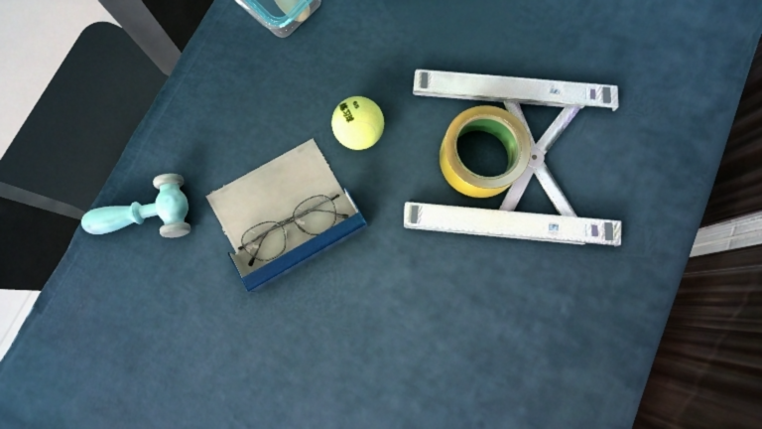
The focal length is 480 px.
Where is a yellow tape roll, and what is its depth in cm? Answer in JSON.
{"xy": [511, 127], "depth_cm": 59.3}
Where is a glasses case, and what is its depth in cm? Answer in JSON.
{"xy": [291, 178], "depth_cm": 62.3}
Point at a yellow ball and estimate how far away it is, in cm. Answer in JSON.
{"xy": [355, 129], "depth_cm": 57.8}
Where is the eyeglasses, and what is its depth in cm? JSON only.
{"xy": [308, 216], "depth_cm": 59.5}
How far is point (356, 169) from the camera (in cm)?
62.9
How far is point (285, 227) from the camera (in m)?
0.611
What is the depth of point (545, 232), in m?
0.600
